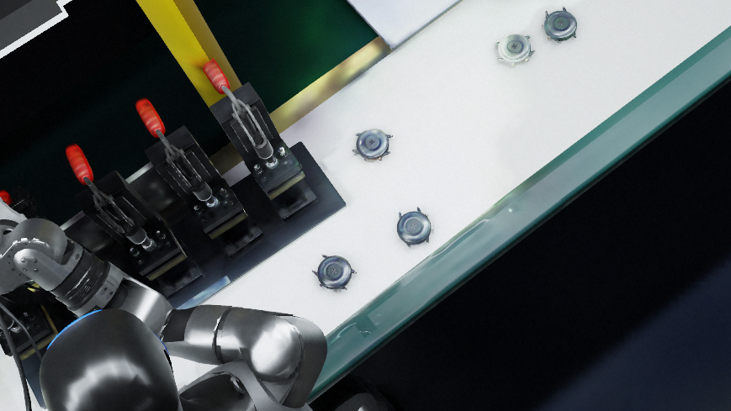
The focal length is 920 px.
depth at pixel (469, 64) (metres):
1.44
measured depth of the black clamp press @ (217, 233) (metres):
1.31
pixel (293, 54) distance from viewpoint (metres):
1.49
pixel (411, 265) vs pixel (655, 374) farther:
pixel (655, 374)
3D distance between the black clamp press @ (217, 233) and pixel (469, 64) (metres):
0.47
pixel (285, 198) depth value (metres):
1.38
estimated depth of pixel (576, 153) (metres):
1.37
